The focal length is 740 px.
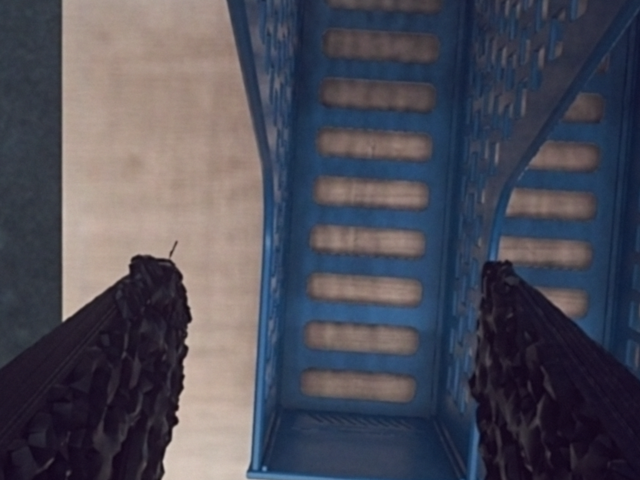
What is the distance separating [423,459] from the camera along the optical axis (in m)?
0.308

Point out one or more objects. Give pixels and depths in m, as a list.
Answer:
- blue plastic file rack [444, 429]: 0.339 m

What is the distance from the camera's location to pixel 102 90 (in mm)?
364

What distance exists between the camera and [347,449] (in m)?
0.314

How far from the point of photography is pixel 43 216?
95.2 cm

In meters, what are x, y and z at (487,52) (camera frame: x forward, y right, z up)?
(0.298, 0.068, 0.076)

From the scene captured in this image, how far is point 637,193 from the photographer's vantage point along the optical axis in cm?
34.0

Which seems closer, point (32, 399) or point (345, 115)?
point (32, 399)

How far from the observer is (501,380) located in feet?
0.289

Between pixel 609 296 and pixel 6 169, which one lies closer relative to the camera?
pixel 609 296

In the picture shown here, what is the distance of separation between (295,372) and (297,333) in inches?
0.76

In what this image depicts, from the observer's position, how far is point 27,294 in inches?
37.77

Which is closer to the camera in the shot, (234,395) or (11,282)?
(234,395)

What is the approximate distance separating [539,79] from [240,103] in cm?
14.6

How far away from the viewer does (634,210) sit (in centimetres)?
34.2

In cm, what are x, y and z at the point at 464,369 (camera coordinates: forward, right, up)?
(30.7, 6.0, -5.4)

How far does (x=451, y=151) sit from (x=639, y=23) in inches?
4.20

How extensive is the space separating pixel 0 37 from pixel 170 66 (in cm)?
68.8
